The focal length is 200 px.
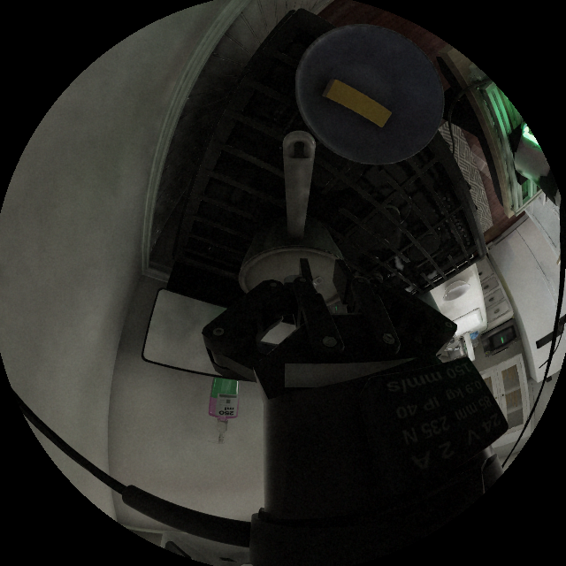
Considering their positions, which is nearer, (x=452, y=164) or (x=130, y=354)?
(x=452, y=164)

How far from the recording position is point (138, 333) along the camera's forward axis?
1.412 ft

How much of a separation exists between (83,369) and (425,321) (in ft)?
1.31

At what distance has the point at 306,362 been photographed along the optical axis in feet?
0.23

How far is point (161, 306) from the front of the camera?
0.39 metres

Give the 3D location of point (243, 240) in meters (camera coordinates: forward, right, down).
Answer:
(0.486, -0.098, -0.105)

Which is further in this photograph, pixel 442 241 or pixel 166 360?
pixel 442 241

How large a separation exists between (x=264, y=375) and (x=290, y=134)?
17.2cm

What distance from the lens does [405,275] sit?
23.17 inches

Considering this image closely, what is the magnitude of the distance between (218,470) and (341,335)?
0.59 metres

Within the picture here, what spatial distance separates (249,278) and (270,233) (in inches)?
3.40

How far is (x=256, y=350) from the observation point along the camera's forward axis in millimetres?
85

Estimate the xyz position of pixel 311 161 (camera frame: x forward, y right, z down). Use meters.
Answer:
(0.160, 0.026, -0.112)

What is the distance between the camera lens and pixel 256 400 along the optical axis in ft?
1.74

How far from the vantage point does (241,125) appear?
232mm

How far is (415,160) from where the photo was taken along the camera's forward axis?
26.8 centimetres

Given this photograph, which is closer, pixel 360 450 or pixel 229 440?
pixel 360 450
